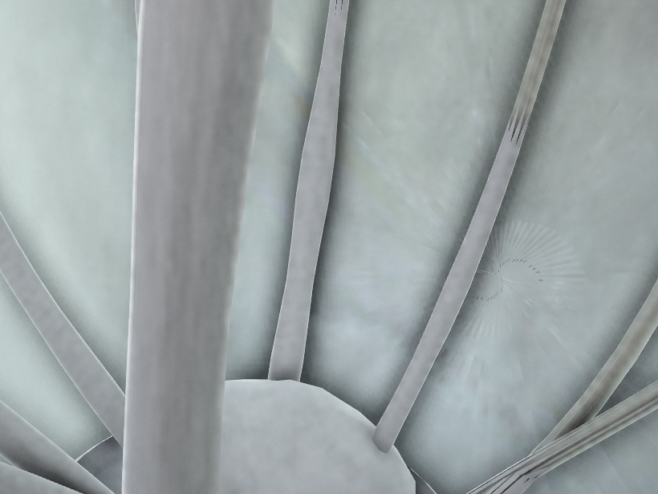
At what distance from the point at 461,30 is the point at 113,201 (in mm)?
47

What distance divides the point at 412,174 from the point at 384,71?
0.041 ft

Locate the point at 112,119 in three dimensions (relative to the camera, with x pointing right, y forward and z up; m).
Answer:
(-0.027, 0.134, 0.016)

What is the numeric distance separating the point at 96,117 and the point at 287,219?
0.092 feet

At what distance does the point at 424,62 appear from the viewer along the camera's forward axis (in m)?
0.125

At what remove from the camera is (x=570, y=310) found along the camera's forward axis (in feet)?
0.399

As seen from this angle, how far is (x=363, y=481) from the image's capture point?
105 mm

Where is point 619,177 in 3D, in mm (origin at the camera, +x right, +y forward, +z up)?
(32, 120, 8)

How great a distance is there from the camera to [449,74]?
125 millimetres

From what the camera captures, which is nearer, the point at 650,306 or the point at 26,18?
the point at 650,306

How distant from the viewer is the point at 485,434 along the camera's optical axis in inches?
4.88

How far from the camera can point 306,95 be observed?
129 mm

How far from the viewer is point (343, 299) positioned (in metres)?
0.128

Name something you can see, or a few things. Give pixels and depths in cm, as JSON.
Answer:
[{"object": "wire whisk", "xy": [356, 493], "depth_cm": 10.4}]

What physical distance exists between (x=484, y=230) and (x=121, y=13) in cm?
5.3

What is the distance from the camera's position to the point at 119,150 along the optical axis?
0.134 meters

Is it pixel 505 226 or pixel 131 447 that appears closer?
pixel 131 447

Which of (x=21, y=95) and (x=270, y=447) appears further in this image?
(x=21, y=95)
